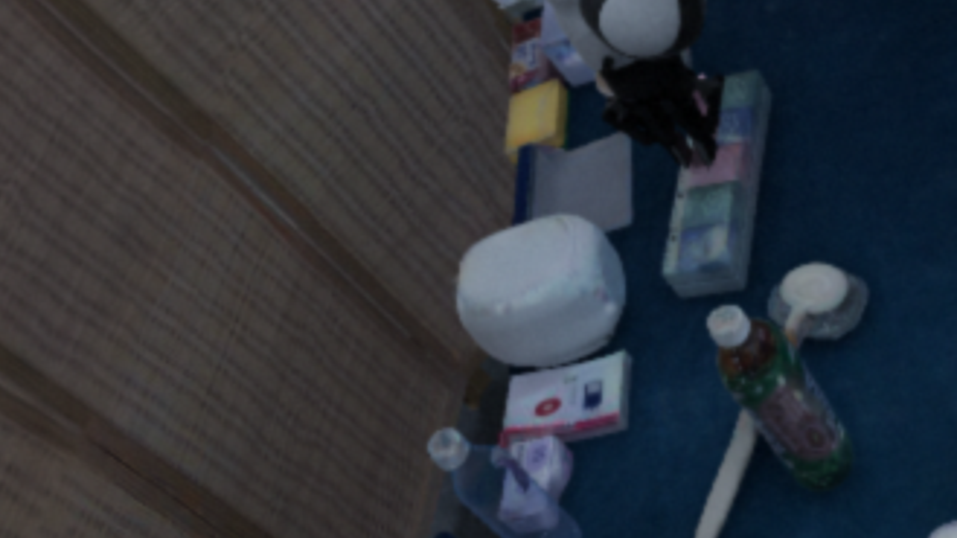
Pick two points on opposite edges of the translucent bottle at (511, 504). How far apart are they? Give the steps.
True size ≈ 5.2 cm
Edges: (490, 526), (535, 481)
Size in pixels = sqrt((535 - 490)^2 + (526 - 481)^2) = 64 px
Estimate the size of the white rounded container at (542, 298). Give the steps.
True size ≈ 16.7 cm
Edges: (467, 331), (617, 256)
Size in pixels = sqrt((617 - 467)^2 + (331 - 256)^2) = 168 px
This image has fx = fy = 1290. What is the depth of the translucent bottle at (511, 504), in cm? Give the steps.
Depth = focal length * true size / size in pixels = 1290 * 5.2 / 64 = 104.8 cm
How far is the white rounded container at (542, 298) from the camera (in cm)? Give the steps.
Depth = focal length * true size / size in pixels = 1290 * 16.7 / 168 = 128.2 cm
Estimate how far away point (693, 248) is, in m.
1.293
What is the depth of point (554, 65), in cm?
166.5
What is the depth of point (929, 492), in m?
1.052
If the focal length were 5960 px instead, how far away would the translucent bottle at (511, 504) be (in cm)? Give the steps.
Depth = focal length * true size / size in pixels = 5960 * 5.2 / 64 = 484.2 cm
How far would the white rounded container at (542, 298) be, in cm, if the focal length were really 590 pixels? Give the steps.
Depth = focal length * true size / size in pixels = 590 * 16.7 / 168 = 58.6 cm
